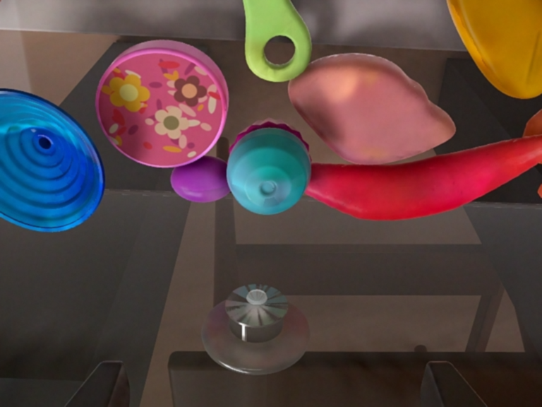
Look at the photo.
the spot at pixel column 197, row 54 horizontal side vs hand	Left
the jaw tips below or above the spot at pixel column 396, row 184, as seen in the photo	Below
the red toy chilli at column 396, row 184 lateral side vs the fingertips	Right
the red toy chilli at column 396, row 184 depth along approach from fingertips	4.5 inches
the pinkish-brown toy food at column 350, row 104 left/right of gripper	Right
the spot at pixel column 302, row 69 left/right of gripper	Right
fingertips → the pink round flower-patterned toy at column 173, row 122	5.1 inches
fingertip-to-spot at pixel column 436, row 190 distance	5.2 inches
